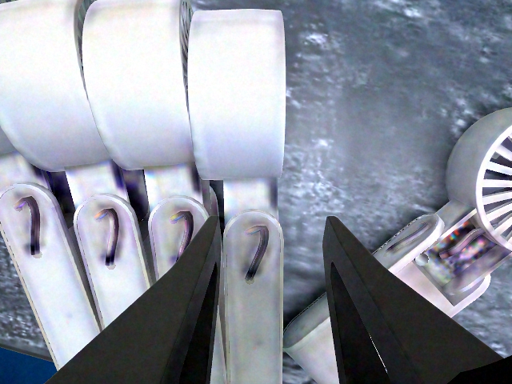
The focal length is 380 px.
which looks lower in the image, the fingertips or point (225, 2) the fingertips
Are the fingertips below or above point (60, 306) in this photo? above
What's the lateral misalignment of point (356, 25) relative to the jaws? right: 1.7 inches
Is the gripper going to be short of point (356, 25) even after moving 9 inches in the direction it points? nope
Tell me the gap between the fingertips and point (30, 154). 3.6 inches
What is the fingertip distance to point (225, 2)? 4.7 inches
